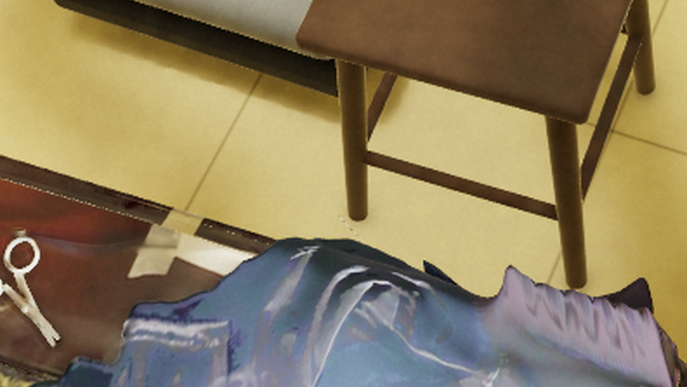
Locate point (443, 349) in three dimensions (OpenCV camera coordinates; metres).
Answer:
(0.063, 0.099, 0.855)

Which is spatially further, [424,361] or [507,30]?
[507,30]

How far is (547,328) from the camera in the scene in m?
0.86

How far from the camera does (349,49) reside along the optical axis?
1395 mm

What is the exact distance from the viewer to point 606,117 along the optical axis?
1622 millimetres

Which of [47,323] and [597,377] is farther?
[47,323]

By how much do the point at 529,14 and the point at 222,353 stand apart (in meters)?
0.66

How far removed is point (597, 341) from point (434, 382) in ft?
0.35

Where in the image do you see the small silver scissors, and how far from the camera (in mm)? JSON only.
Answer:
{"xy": [37, 318], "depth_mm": 915}

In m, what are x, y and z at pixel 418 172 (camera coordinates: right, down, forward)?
(0.091, -0.025, 1.625)

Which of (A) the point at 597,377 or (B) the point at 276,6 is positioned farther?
(B) the point at 276,6

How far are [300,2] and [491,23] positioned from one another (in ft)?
1.29

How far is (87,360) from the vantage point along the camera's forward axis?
2.838 feet

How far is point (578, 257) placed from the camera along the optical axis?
1.63 m

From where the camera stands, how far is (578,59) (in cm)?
134.8

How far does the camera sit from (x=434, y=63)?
53.97 inches

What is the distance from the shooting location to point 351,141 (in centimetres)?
160.6
